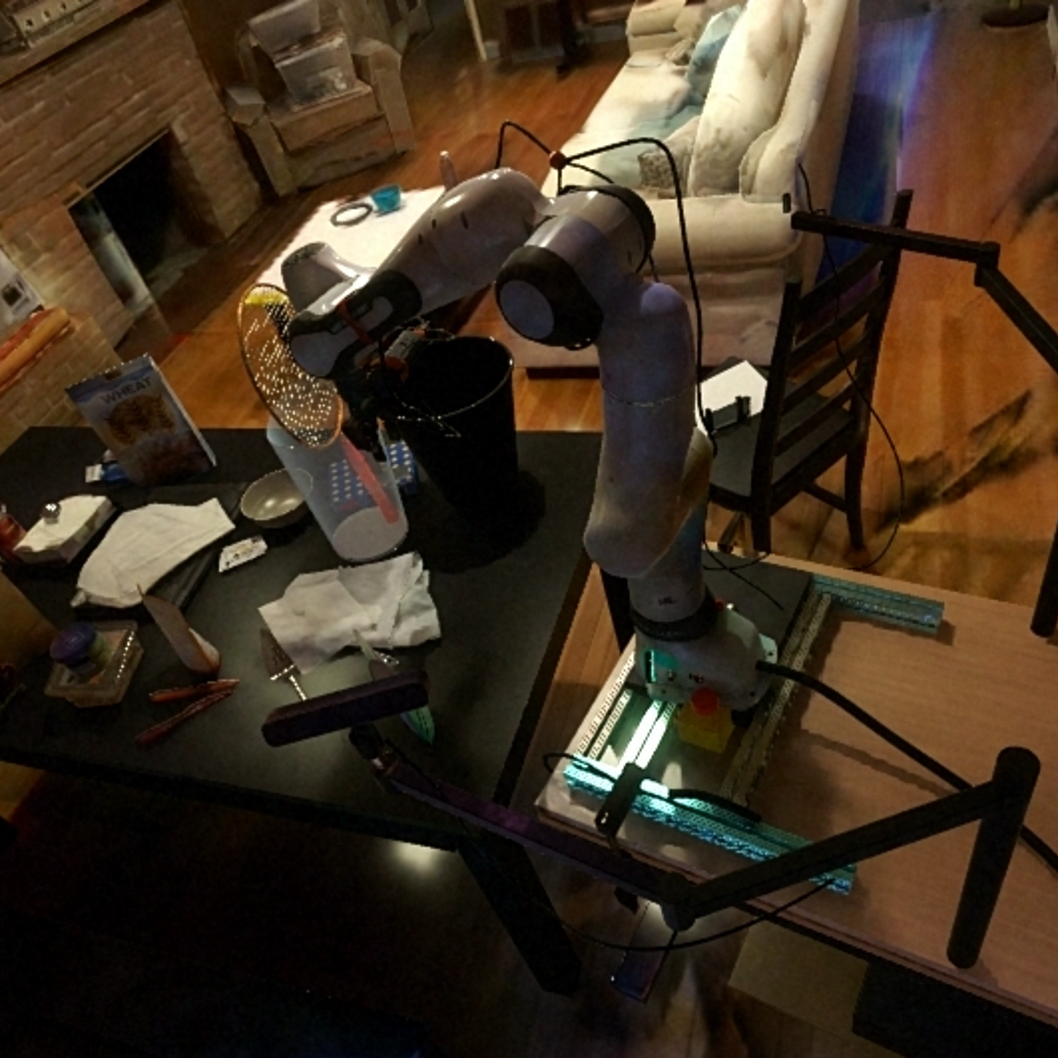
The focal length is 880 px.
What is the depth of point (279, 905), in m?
2.15
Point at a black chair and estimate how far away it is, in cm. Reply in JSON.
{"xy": [792, 457], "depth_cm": 218.3}
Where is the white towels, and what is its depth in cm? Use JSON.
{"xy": [411, 594], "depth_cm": 165.6}
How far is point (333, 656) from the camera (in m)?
1.63
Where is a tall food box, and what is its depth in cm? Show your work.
Location: (154, 459)
Opposite edges: (106, 370), (177, 482)
Size in pixels = √((177 - 106)² + (482 - 370)²) = 133 px
True size ≈ 30.9 cm
Distance = focal length · true size / size in pixels = 880 · 30.9 / 133 = 204.5 cm
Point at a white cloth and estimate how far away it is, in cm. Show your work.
Location: (128, 540)
Opposite edges: (71, 605), (200, 504)
Size in pixels = √((200 - 71)² + (605 - 504)²) = 164 px
True size ≈ 33.6 cm
Distance = focal length · true size / size in pixels = 880 · 33.6 / 164 = 180.3 cm
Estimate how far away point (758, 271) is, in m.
2.87
